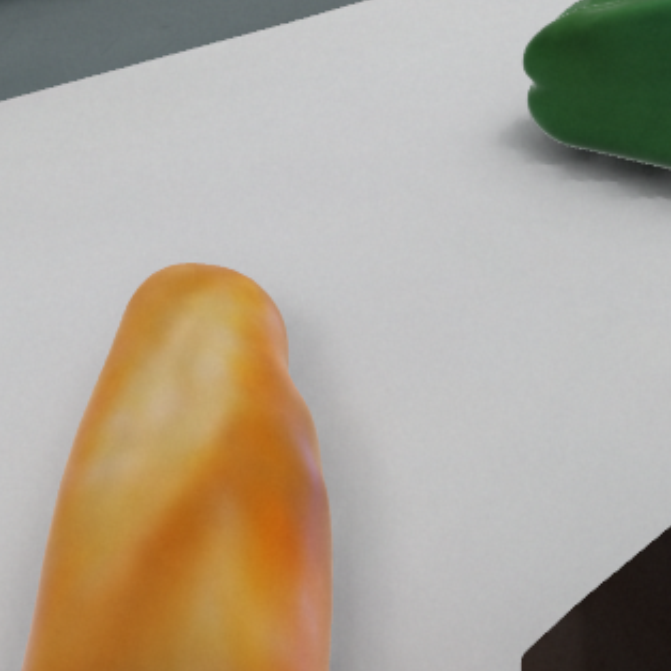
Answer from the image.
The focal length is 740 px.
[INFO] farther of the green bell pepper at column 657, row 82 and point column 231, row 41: point column 231, row 41
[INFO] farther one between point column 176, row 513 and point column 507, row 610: point column 507, row 610
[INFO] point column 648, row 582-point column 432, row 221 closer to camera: point column 648, row 582
